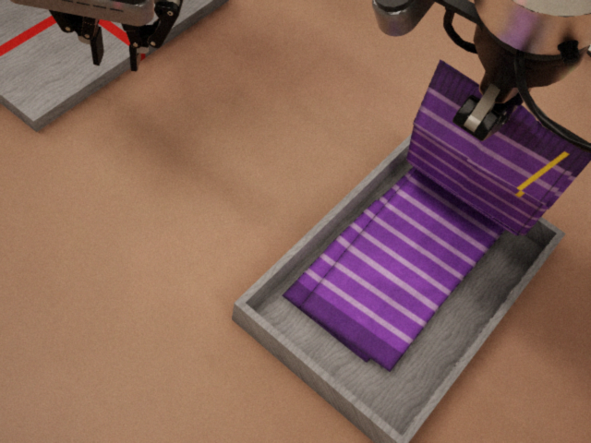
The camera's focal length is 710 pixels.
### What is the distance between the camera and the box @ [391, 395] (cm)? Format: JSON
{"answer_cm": 71.5}

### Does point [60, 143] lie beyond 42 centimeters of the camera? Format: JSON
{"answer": true}

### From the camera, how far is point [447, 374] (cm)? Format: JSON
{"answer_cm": 73.5}

